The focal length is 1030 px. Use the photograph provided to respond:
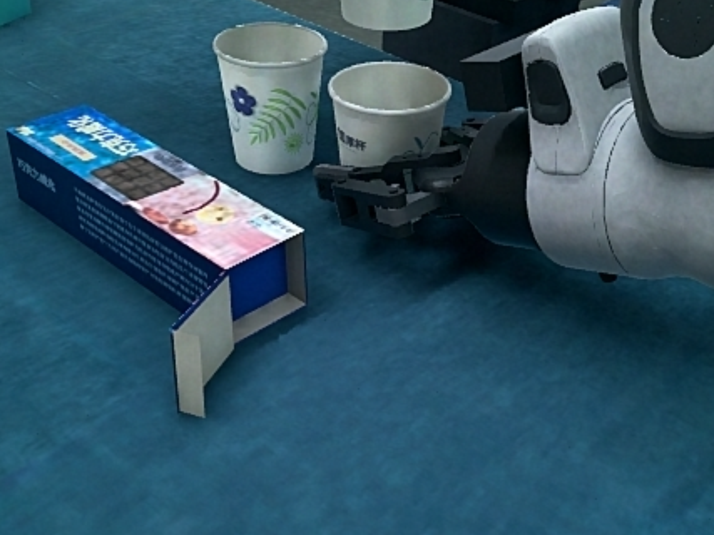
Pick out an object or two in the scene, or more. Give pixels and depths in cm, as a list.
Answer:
- white paper cups (388, 126): 58.2 cm

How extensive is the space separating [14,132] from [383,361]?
0.885ft

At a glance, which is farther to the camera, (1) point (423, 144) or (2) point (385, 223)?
(1) point (423, 144)

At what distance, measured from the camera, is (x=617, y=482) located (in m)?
0.453

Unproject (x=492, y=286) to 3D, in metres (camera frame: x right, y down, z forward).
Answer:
(0.076, 0.011, 0.579)

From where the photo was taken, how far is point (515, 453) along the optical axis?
468 millimetres

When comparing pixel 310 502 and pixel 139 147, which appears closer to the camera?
pixel 310 502

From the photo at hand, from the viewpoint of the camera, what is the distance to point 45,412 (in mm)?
491

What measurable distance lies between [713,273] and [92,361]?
300mm

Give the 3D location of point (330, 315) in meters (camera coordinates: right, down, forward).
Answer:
(-0.014, 0.025, 0.555)

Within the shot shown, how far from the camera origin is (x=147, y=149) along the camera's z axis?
23.85 inches

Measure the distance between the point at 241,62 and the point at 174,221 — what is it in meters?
0.140

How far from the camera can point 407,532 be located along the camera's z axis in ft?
1.409

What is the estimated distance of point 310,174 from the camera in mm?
685

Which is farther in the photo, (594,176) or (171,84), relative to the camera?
(171,84)

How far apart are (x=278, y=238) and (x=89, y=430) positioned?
0.424 feet

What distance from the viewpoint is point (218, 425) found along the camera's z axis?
48.3 cm

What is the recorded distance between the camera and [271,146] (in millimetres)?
669
